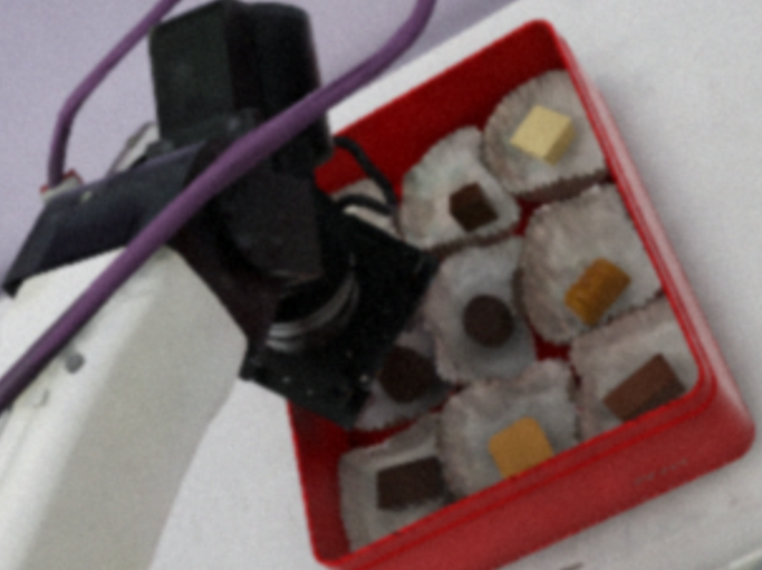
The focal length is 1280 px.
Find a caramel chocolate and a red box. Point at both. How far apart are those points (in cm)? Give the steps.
Caramel chocolate: at (594, 298), depth ≈ 63.5 cm
Red box: at (601, 490), depth ≈ 56.8 cm
Gap across the image ≈ 7.9 cm
Depth gap = 63.5 - 56.8 = 6.7 cm
Straight-line distance = sqrt(gap across the image^2 + depth gap^2) = sqrt(7.9^2 + 6.7^2) = 10.4 cm
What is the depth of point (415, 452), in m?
0.65
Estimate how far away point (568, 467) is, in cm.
55.0
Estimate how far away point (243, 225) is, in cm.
41.3
